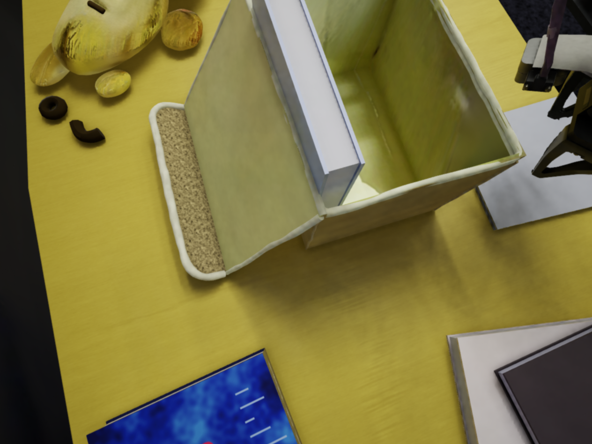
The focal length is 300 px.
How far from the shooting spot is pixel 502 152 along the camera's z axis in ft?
0.921

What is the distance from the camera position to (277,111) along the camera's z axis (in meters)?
0.269

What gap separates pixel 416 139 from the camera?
1.341 feet

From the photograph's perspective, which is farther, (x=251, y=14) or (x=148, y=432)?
(x=148, y=432)

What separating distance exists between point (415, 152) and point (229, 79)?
0.864 ft

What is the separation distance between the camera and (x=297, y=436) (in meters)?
0.332

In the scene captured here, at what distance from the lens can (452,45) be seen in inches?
11.86

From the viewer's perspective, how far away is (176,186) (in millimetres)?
389

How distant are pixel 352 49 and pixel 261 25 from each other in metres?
0.205

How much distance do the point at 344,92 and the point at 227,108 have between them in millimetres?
209

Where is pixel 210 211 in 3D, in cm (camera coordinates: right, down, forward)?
(-11.6, -1.4, 40.3)

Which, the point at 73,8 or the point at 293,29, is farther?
the point at 73,8

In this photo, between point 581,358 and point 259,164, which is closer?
point 259,164

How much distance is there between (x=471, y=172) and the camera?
255 millimetres

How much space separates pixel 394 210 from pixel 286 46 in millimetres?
195

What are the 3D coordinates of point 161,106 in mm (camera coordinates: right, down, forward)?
(-187, -162, 416)

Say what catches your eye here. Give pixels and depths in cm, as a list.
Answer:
- yellow-brown animal toy (124, 25): 41.1 cm

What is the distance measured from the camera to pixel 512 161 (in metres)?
0.263
